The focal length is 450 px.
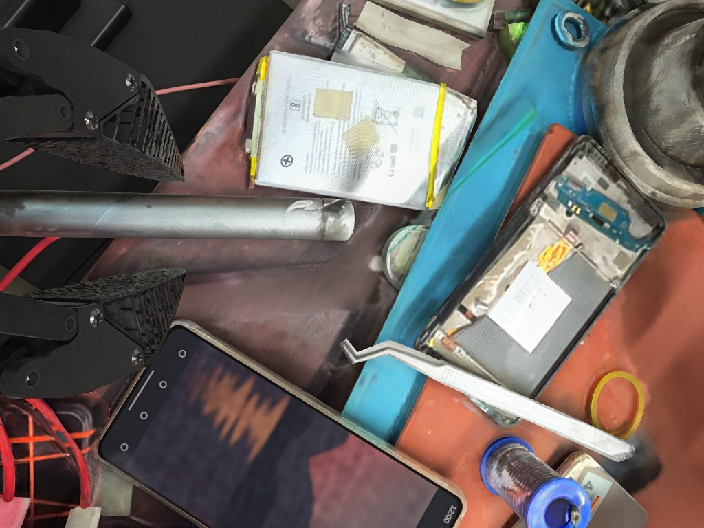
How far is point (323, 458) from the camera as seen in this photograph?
217mm

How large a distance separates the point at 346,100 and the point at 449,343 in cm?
13.3

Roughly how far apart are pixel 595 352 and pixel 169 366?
22.2cm

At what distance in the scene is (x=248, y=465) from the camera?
0.218 meters

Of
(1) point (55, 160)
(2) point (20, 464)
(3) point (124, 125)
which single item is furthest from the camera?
(1) point (55, 160)

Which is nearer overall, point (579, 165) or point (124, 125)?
point (124, 125)

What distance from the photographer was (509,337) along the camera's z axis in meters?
0.226

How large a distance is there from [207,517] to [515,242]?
0.201 meters

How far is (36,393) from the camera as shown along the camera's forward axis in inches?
4.02

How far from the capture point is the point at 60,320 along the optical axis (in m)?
0.109

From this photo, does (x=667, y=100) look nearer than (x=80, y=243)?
Yes

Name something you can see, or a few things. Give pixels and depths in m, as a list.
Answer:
- cream tape strip (423, 42): 0.247 m
- white tweezers (471, 386): 0.213 m
- silver cylindrical rod (260, 219): 0.218 m
- red cable (85, 485): 0.200 m
- white flat battery (386, 149): 0.236 m
- solder spool (553, 492): 0.192 m

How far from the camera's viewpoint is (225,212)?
0.704ft

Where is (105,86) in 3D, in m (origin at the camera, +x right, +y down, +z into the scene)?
(-0.068, -0.049, 0.124)

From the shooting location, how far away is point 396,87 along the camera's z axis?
235mm

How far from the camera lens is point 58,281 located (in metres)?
0.674

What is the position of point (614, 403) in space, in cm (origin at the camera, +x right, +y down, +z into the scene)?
(14.4, 7.6, 24.6)

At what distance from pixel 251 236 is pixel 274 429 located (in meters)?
0.095
